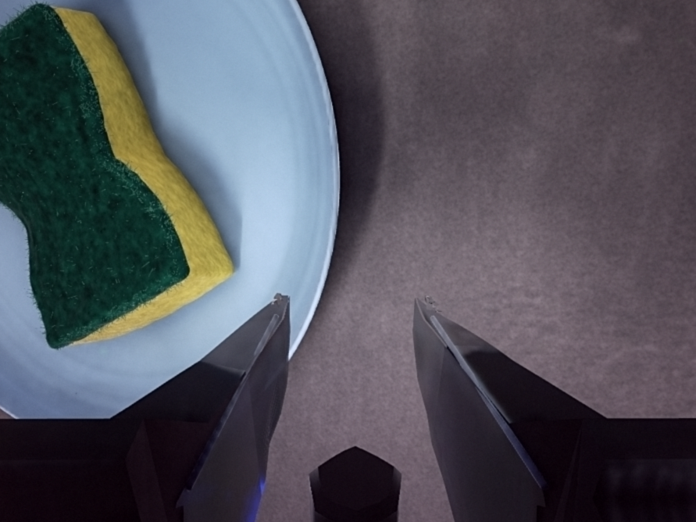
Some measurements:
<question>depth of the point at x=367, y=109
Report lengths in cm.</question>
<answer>About 17.6 cm from the camera.</answer>
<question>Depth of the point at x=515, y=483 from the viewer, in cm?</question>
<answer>I'd say 8.2 cm.</answer>
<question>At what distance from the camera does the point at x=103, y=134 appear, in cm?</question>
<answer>The depth is 17.8 cm.</answer>
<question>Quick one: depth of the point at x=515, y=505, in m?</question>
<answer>Roughly 0.082 m.</answer>
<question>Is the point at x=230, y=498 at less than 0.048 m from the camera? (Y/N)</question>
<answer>N.</answer>
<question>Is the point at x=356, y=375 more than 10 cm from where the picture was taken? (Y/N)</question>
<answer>Y.</answer>
